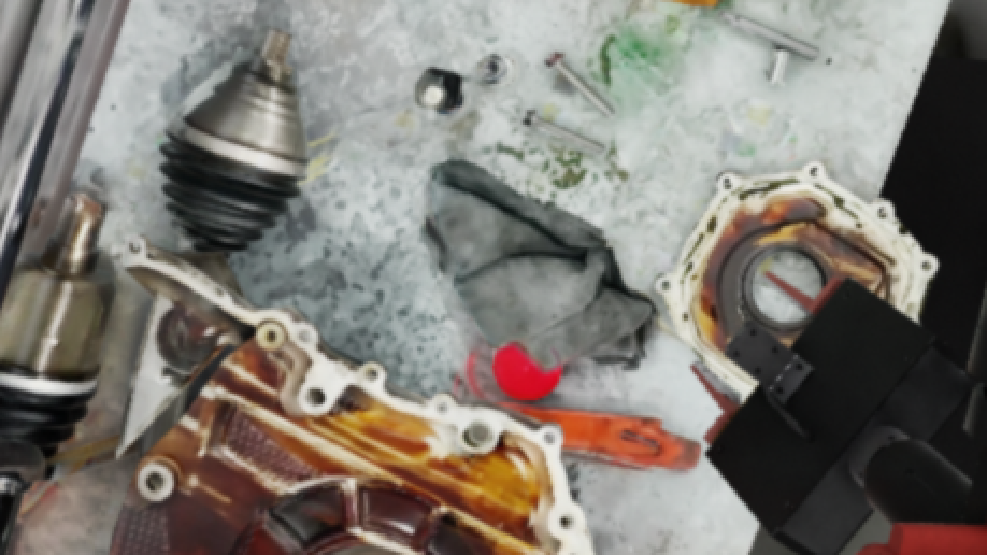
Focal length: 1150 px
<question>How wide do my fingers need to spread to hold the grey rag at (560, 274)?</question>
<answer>Roughly 0.11 metres</answer>
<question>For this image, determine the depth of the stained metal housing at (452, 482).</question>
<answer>Roughly 0.75 metres</answer>
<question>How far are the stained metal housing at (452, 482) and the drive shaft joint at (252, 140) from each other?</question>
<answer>Roughly 0.26 metres</answer>
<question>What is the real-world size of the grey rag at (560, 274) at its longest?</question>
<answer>Roughly 0.18 metres</answer>
